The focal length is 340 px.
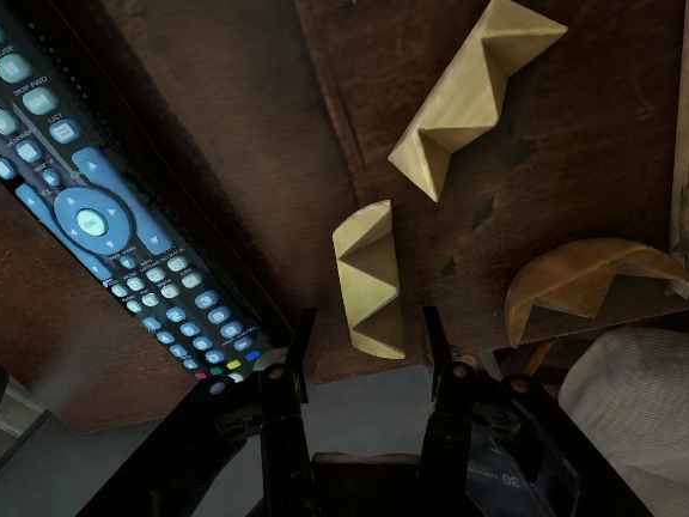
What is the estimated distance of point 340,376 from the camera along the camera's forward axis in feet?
0.64

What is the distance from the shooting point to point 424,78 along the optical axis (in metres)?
0.12

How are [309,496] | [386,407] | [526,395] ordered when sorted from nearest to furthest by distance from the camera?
[309,496]
[526,395]
[386,407]

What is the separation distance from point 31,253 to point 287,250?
0.12 meters

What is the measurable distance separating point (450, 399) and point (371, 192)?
85 mm

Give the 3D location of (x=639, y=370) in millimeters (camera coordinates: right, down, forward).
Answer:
(305, 115, 321)

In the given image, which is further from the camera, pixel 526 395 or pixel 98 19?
pixel 98 19

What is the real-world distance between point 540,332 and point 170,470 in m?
0.17

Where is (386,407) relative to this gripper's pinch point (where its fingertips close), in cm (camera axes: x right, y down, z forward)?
(3.2, 12.5, 18.6)

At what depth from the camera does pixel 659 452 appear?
1.153 feet

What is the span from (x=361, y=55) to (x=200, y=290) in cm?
10.8

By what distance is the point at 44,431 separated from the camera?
0.808 ft

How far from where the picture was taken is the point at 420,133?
0.11 m

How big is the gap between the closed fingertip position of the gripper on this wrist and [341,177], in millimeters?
68

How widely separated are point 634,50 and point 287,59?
12.3cm

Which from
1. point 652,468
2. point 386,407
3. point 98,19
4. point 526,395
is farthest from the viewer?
point 652,468

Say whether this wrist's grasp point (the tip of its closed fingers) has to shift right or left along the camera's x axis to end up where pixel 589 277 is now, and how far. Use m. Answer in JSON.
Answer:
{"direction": "right", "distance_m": 0.084}

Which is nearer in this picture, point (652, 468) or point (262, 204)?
point (262, 204)

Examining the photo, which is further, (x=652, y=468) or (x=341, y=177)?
(x=652, y=468)

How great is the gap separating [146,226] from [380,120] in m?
0.09

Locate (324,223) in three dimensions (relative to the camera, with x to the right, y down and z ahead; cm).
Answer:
(-0.8, -1.6, 15.2)

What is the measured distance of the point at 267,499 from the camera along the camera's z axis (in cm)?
8.0

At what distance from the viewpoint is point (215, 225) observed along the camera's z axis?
15.7 centimetres

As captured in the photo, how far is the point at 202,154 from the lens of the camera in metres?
0.14

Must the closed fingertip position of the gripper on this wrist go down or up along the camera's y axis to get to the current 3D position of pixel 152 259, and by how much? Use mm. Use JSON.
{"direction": "up", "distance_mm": 29}

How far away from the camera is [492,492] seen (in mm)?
314

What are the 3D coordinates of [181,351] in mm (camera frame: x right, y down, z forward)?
(-70, 40, 156)
